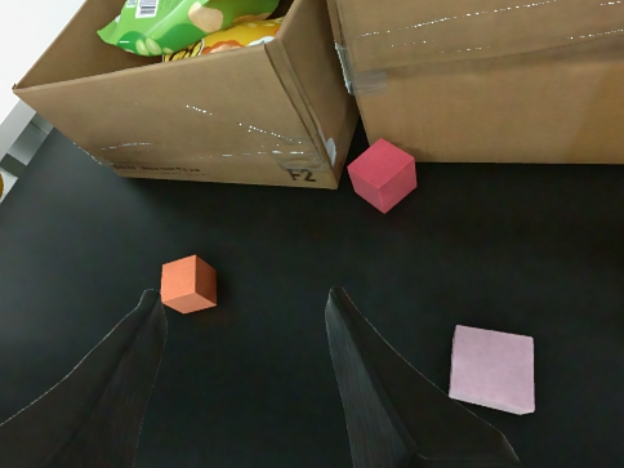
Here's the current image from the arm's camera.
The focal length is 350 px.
the orange cube at column 191, row 289 further than 600 millimeters from cam
True or false? -> False
depth of the light pink cube at column 476, row 374
Answer in millimeters. -> 196
What depth would a depth sensor at the camera report for the spot at pixel column 493, row 14? Answer in millimeters. -> 178
How far is it from the light pink cube at column 476, row 374 over to the green snack bag at column 215, row 0? Answer in millimeters. -> 322
Need depth of the spot at pixel column 246, row 292 from the camera. Answer in millimeters. -> 295
